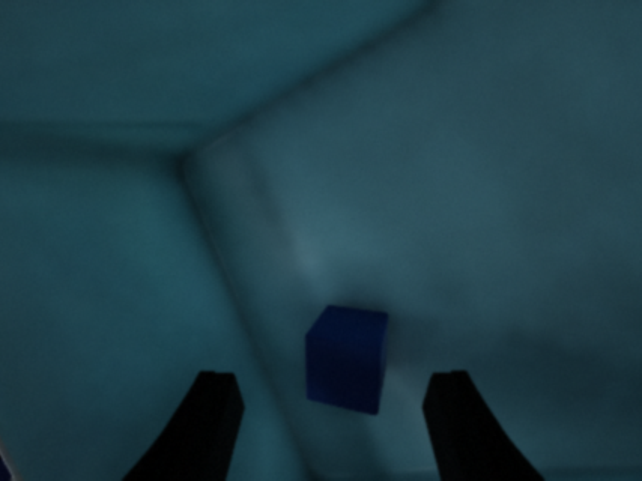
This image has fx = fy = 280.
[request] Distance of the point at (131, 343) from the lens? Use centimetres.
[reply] 12.2 cm from the camera.
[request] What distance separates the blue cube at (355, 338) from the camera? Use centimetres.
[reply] I'd estimate 11.9 cm.
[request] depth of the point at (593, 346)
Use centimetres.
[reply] It's about 11.6 cm away.
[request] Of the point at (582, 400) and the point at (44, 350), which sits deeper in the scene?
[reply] Looks like the point at (582, 400).
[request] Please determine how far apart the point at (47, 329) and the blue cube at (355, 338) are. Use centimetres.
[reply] Roughly 11.2 cm.
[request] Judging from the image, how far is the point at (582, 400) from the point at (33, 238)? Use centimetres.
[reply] The distance is about 23.6 cm.
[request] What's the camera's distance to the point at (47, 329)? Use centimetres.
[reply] Roughly 10.2 cm.
